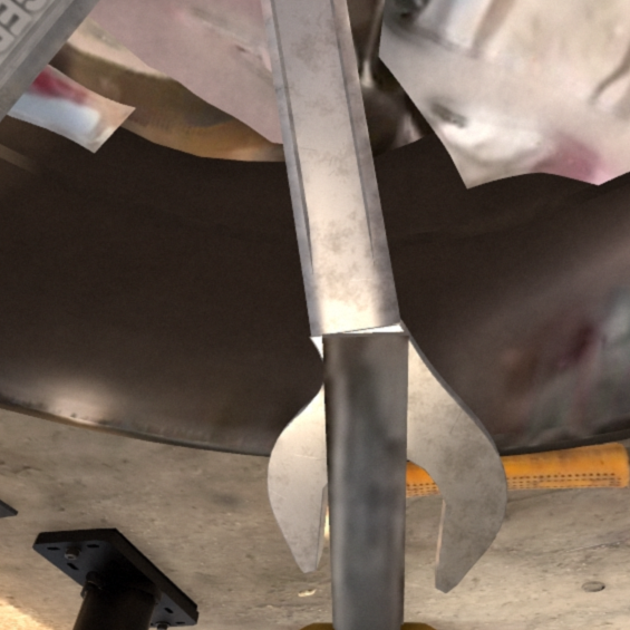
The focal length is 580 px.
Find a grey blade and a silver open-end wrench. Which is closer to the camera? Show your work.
Grey blade: at (359, 554), depth ≈ 8.9 cm
Silver open-end wrench: at (449, 433), depth ≈ 12.6 cm
Depths: 8.9 < 12.6
Answer: grey blade
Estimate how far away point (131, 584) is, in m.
0.514
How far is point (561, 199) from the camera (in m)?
0.170
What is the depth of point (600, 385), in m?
0.135
